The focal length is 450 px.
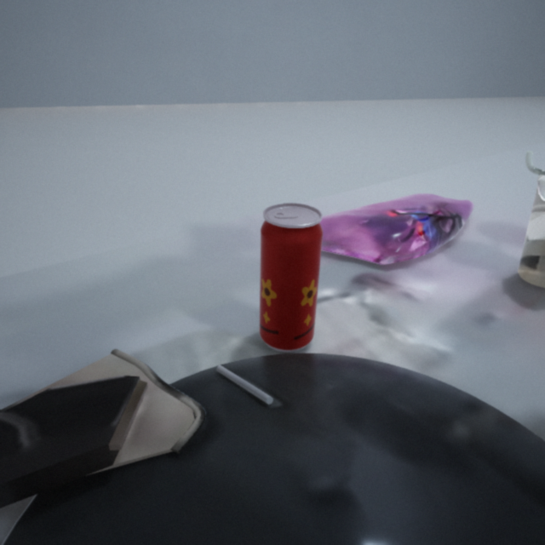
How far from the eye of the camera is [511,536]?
25.8 centimetres

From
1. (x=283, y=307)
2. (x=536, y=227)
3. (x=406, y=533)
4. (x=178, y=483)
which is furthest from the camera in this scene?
(x=536, y=227)

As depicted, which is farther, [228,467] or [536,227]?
[536,227]

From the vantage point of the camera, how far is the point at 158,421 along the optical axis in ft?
1.084

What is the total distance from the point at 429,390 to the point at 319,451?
0.449 feet

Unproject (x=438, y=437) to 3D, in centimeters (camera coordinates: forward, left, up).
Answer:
(32.2, -11.9, -11.8)

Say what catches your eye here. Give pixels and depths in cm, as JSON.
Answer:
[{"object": "red can", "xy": [290, 271], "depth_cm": 40.8}, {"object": "purple bag", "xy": [437, 221], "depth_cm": 66.9}, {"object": "light grey rod", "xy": [219, 368], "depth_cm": 40.2}]

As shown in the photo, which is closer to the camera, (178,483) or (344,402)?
(178,483)

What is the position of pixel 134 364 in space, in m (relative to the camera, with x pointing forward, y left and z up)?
(0.393, 0.120, -0.080)

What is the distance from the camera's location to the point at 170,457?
30.5 cm

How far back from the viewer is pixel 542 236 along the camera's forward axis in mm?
558

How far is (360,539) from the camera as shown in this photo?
24.5 centimetres

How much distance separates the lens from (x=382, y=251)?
0.616 meters

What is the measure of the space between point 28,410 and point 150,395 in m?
0.087

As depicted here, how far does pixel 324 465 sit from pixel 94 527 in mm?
143

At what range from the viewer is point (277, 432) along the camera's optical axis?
1.036ft

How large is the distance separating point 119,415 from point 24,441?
66 millimetres

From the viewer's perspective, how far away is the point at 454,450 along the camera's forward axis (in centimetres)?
31.1
